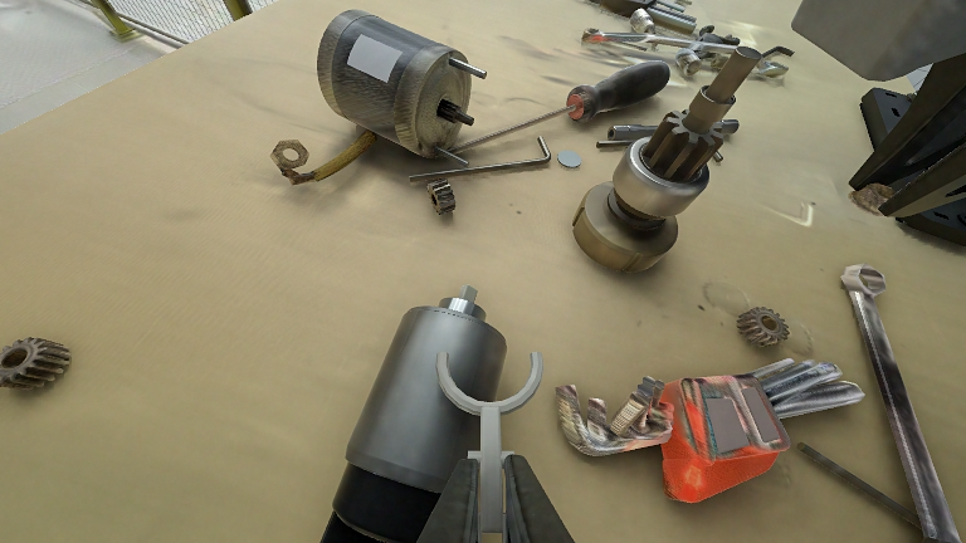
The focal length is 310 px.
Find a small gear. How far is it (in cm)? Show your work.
Location: (25, 363)
Opposite edges: (35, 338), (35, 385)
Size in the image = 385 − 338 = 47 px
Real size ≈ 2.1 cm
Depth = focal length × real size ÷ size in the image = 310 × 2.1 ÷ 47 = 13.9 cm
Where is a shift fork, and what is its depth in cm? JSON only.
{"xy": [489, 471], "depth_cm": 8.4}
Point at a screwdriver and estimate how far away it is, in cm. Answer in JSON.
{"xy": [644, 74], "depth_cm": 26.8}
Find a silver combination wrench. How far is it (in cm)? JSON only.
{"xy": [901, 419], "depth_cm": 15.5}
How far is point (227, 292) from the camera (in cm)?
17.0
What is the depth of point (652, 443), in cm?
14.1
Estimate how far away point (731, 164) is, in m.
0.260
